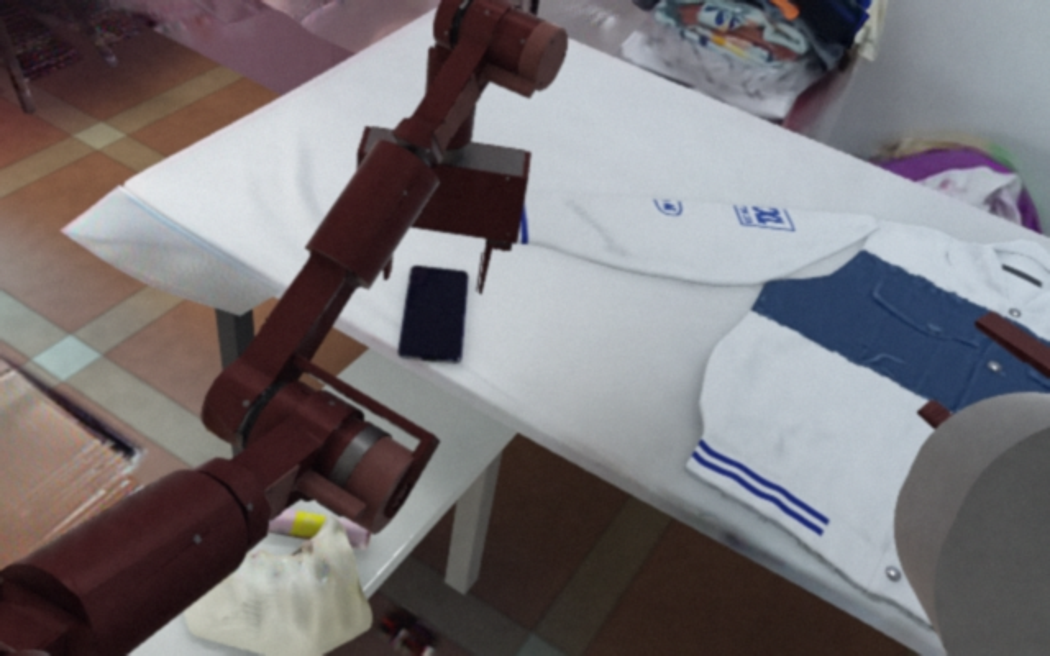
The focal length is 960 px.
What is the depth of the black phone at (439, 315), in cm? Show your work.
True size ~ 7.4 cm
Edges: (403, 311), (465, 318)
Size in pixels = sqrt((465 - 403)**2 + (318 - 311)**2) = 62 px
Distance from the camera = focal length * true size / size in pixels = 960 * 7.4 / 62 = 114.6 cm
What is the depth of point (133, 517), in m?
0.522
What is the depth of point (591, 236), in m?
1.279
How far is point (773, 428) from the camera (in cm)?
107.1
